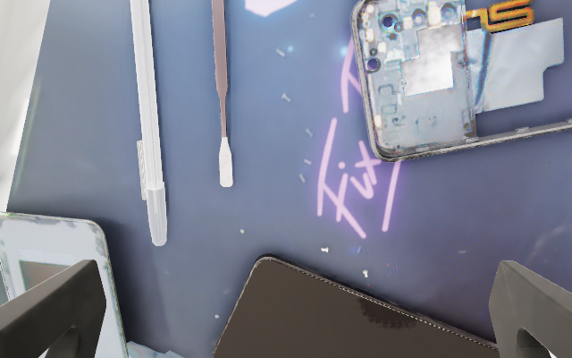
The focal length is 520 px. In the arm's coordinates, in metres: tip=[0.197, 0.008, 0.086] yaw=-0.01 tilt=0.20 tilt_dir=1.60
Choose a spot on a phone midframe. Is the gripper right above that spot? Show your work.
Phone midframe: at (423, 53)
Going straight down, the gripper lands at: (298, 132)
Offset right in the picture ≈ 0.056 m
Offset up in the picture ≈ 0.038 m
Picture right, in the arm's axes = (cos(yaw), sin(yaw)) = (cos(-0.01), sin(-0.01)) = (1.000, -0.010)
Picture up, in the arm's axes = (-sin(yaw), cos(yaw)) = (0.010, 1.000)
Move = offset right × picture right + offset up × picture up = 0.056 × (1.000, -0.010) + 0.038 × (0.010, 1.000) = (0.056, 0.037) m
Target = tip + move = (0.197, 0.008) + (0.056, 0.037) = (0.253, 0.045) m
Distance to move = √(0.056² + 0.037²) = 0.067 m
Lined up (within 0.02 m)? 0.067 ≥ 0.02, so no
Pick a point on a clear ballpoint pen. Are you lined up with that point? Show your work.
Clear ballpoint pen: at (143, 59)
Going straight down, the gripper lands at: (298, 132)
Offset right in the picture ≈ -0.069 m
Offset up in the picture ≈ 0.035 m
Picture right, in the arm's axes = (cos(yaw), sin(yaw)) = (cos(-0.01), sin(-0.01)) = (1.000, -0.010)
Picture up, in the arm's axes = (-sin(yaw), cos(yaw)) = (0.010, 1.000)
Move = offset right × picture right + offset up × picture up = -0.069 × (1.000, -0.010) + 0.035 × (0.010, 1.000) = (-0.069, 0.036) m
Target = tip + move = (0.197, 0.008) + (-0.069, 0.036) = (0.128, 0.044) m
Distance to move = √((-0.069)² + 0.036²) = 0.078 m
Lined up (within 0.02 m)? 0.078 ≥ 0.02, so no
